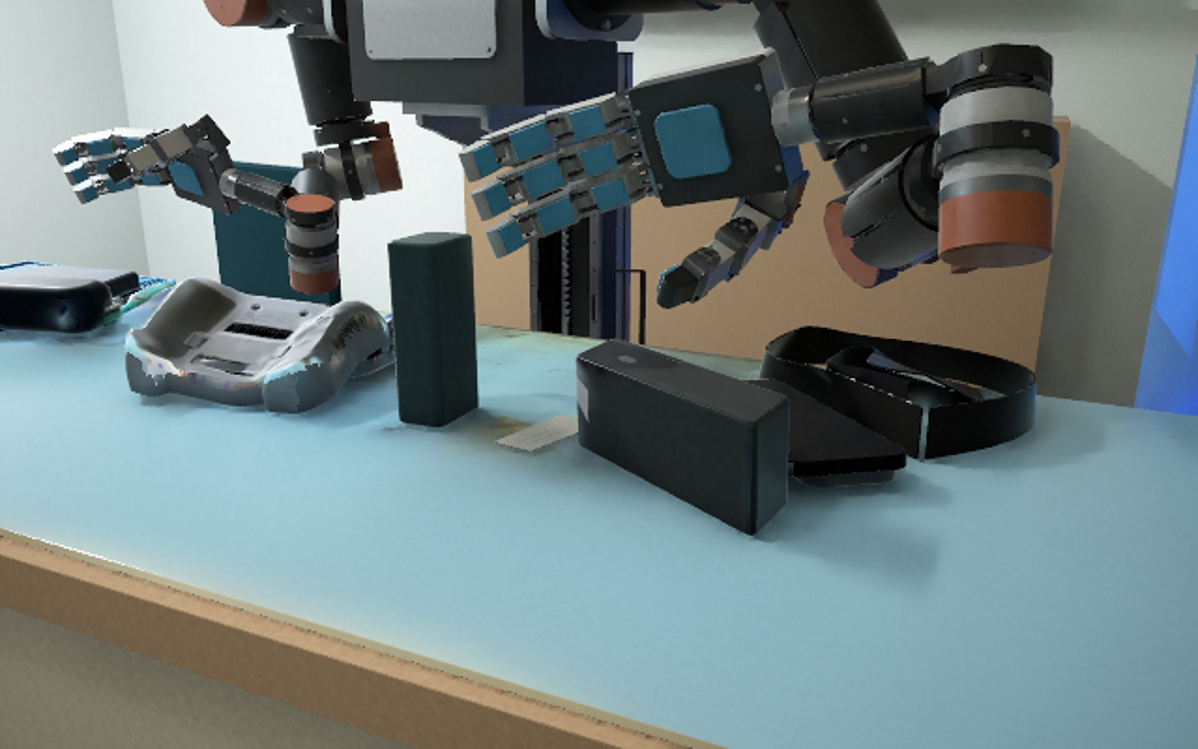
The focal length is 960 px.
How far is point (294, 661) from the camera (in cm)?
39.9
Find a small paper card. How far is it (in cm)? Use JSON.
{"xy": [538, 437], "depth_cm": 60.4}
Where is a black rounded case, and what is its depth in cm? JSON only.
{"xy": [73, 304], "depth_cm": 82.1}
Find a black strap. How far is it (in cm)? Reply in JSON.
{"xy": [856, 384], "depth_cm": 62.0}
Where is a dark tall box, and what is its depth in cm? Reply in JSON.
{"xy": [448, 379], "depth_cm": 62.0}
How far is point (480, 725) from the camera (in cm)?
36.4
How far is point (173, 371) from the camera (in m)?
0.668
